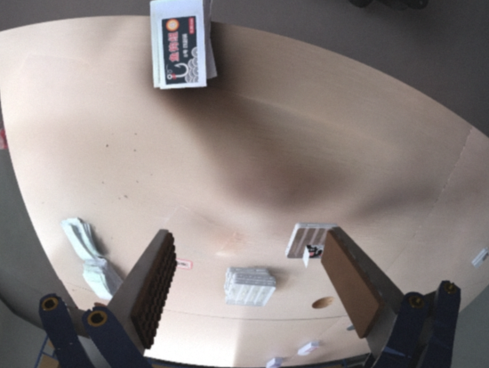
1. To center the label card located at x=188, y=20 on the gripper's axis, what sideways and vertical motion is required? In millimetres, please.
left by 46 and up by 146
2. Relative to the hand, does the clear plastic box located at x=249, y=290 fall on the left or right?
right
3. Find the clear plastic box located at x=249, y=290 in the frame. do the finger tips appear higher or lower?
higher
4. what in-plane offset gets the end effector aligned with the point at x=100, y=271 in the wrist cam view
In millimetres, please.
left by 238 and down by 190
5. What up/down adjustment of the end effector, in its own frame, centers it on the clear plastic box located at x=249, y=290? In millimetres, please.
down by 191
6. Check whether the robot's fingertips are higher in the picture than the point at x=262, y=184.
no
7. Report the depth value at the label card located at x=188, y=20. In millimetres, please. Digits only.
168
